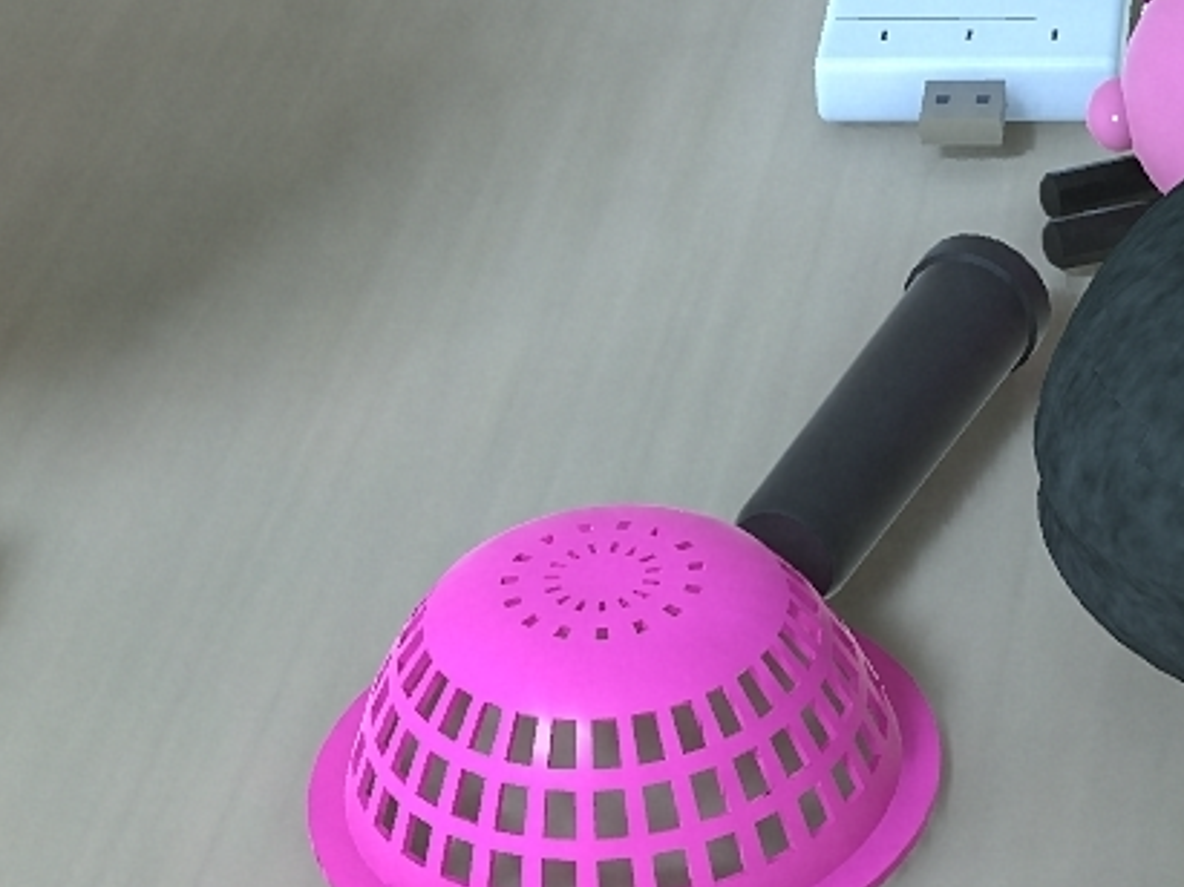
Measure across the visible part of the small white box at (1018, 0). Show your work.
Physical size ~ 4.6 cm
Edges: (830, 0), (1131, 0)
Size in the image = 1131 - 830 = 301 px
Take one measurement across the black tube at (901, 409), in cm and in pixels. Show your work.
Physical size ~ 1.7 cm
Edges: (848, 365), (949, 448)
Size in the image = sqrt((949 - 848)**2 + (448 - 365)**2) = 131 px
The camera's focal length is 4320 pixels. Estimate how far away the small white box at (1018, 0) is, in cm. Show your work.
Distance = focal length * physical size / size in the image = 4320 * 4.6 / 301 = 66.0 cm
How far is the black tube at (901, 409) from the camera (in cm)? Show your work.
Distance = focal length * physical size / size in the image = 4320 * 1.7 / 131 = 56.1 cm
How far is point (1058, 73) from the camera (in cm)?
64.7
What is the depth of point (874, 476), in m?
0.548
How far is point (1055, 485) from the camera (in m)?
0.500
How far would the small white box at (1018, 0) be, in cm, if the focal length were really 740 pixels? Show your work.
Distance = focal length * physical size / size in the image = 740 * 4.6 / 301 = 11.3 cm
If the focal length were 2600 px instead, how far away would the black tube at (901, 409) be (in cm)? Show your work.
Distance = focal length * physical size / size in the image = 2600 * 1.7 / 131 = 33.7 cm
